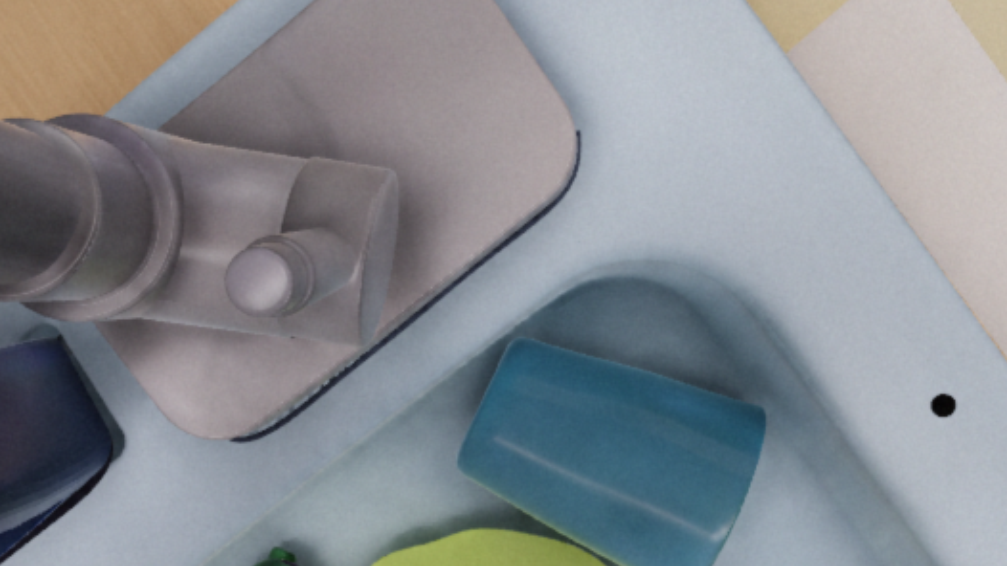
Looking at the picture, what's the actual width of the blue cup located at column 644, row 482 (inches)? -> I'd say 1.3 in.
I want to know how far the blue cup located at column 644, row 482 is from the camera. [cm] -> Around 18.6 cm.
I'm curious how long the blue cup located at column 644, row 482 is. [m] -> close to 0.048 m
